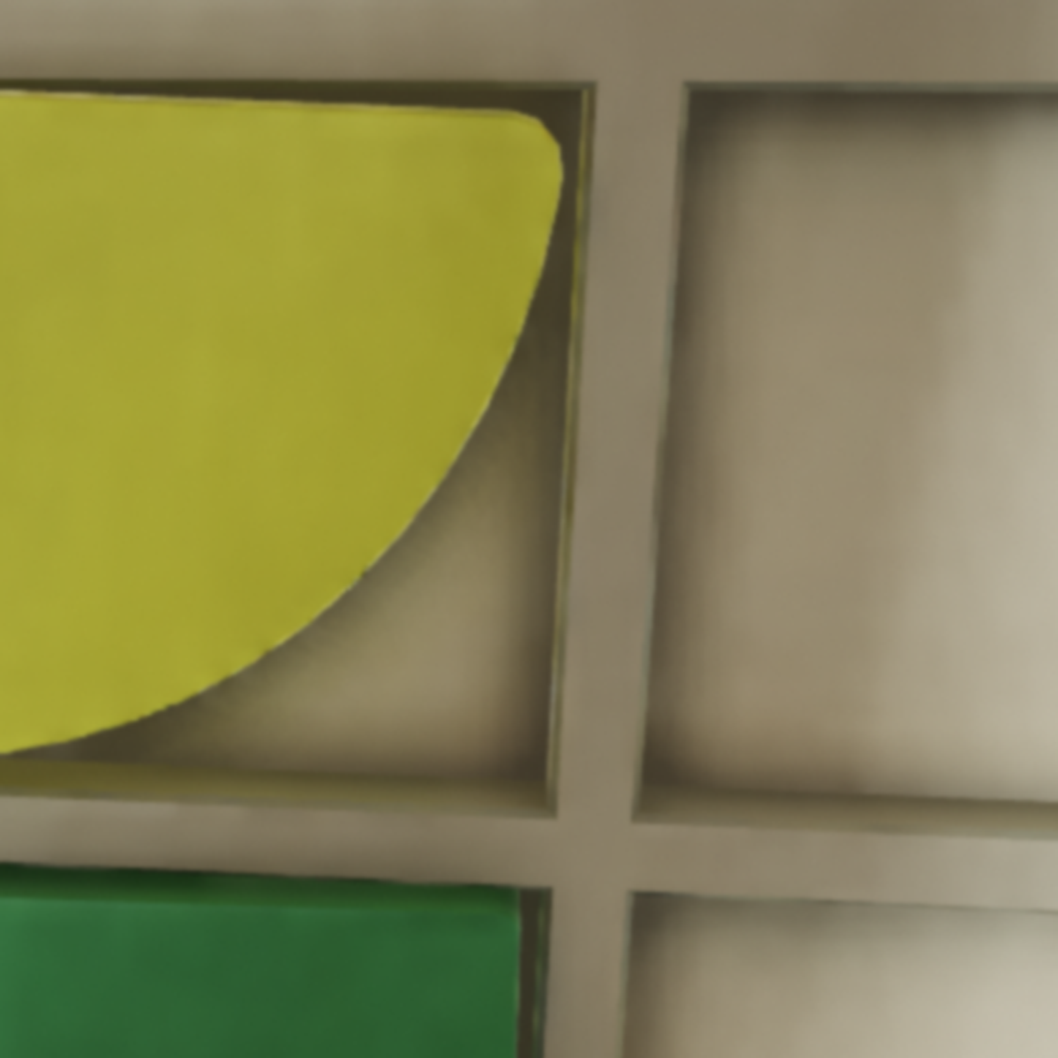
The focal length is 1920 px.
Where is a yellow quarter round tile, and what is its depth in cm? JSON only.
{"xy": [183, 349], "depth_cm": 6.8}
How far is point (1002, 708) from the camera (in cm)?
7.4
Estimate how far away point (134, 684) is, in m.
0.072
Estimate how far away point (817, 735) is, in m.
0.075
